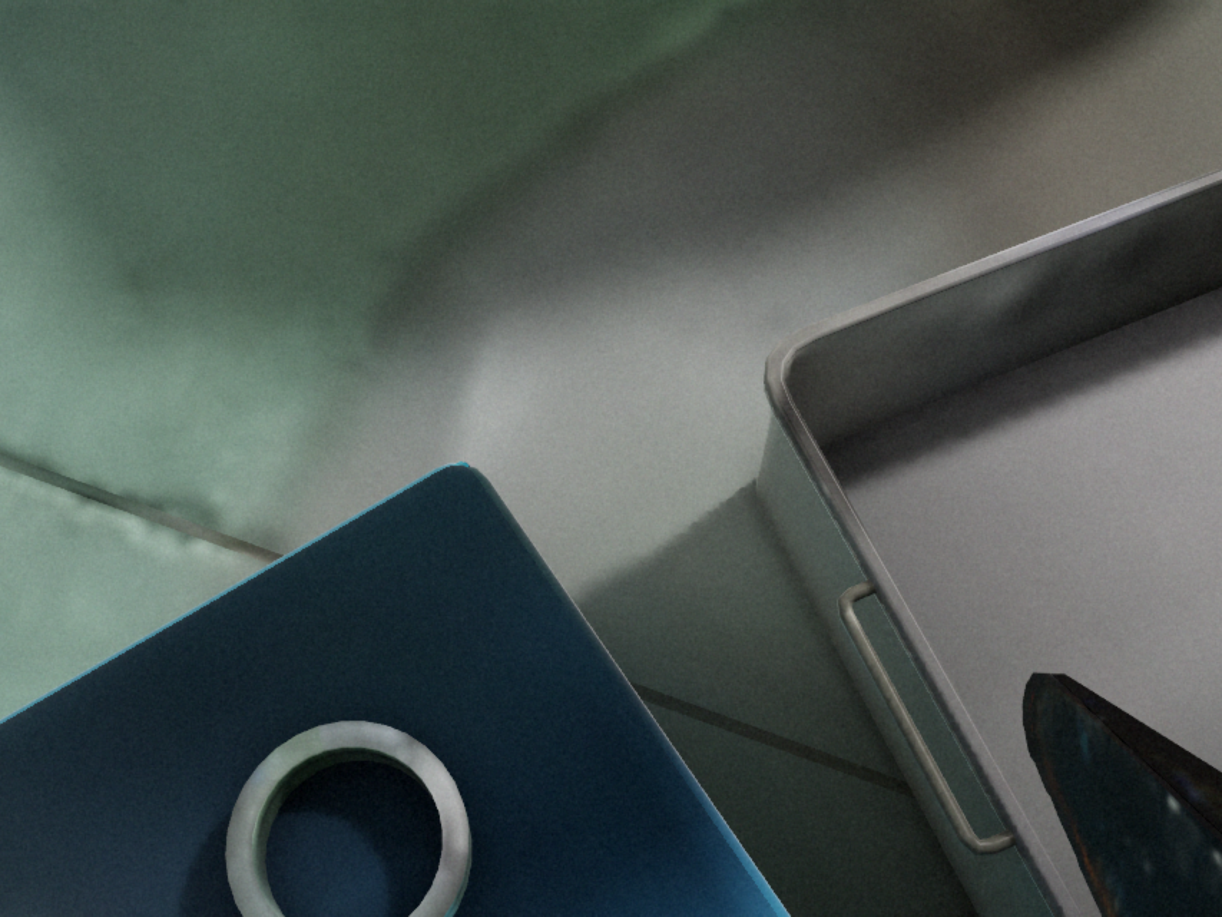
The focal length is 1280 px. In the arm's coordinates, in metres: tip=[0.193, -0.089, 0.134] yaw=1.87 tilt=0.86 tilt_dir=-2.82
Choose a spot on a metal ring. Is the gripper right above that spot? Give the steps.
Metal ring: at (357, 735)
Going straight down, the gripper lands at: (511, 863)
Error right in the picture ≈ -0.034 m
Error up in the picture ≈ 0.025 m
Picture right, in the arm's axes = (cos(yaw), sin(yaw)) = (cos(1.87), sin(1.87)) = (-0.295, 0.956)
Picture up, in the arm's axes = (-sin(yaw), cos(yaw)) = (-0.956, -0.295)
Move = error right · picture right + error up · picture up = -0.034 · (-0.295, 0.956) + 0.025 · (-0.956, -0.295) = (-0.014, -0.040) m
Goal = tip + move = (0.193, -0.089) + (-0.014, -0.040) = (0.179, -0.129) m
Distance to move = √((-0.014)² + (-0.040)²) = 0.042 m
Lined up (within 0.02 m)? 0.042 ≥ 0.02, so no
